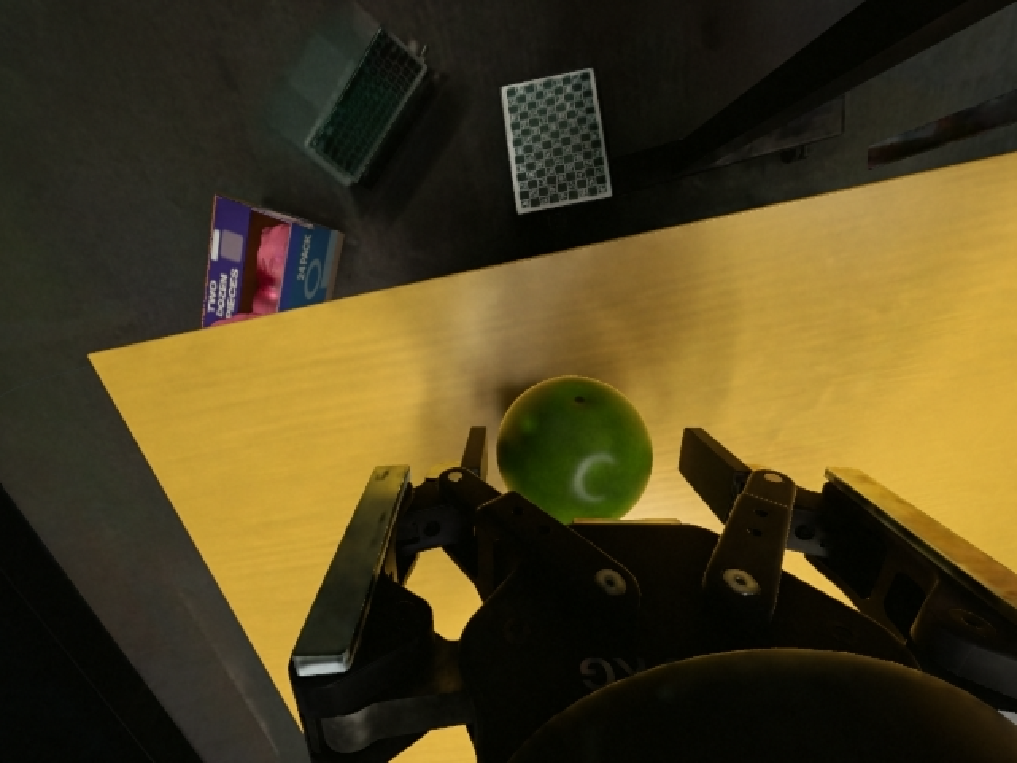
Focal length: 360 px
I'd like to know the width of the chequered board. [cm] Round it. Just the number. 20
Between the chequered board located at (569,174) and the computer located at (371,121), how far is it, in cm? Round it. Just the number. 41
